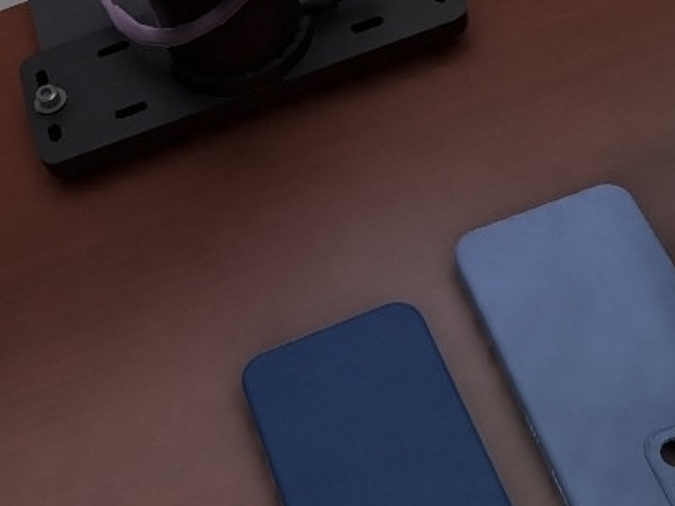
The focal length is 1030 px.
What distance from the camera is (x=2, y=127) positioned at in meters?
0.49

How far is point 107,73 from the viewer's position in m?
0.47

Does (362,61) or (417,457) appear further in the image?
(362,61)

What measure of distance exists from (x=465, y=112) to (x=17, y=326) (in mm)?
210

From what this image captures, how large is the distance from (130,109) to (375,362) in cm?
16.9

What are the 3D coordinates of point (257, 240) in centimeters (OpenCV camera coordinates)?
(-3.4, -0.5, 43.1)

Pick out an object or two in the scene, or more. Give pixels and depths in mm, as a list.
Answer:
- light blue phone case [601,329]: 372 mm
- dark blue phone case [399,496]: 349 mm

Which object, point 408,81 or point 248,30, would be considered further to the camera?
point 408,81

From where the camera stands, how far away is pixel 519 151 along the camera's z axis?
1.425 feet

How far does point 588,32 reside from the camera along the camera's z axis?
0.46 meters

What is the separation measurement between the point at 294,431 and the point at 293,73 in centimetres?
16.6

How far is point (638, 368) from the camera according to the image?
0.36m

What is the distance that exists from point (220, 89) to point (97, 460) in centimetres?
16.7

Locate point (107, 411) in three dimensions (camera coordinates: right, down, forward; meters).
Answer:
(-0.089, 0.062, 0.397)

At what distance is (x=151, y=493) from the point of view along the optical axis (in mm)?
376

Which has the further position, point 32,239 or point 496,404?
point 32,239

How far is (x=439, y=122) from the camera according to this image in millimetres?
450

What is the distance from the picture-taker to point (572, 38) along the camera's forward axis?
0.46 m
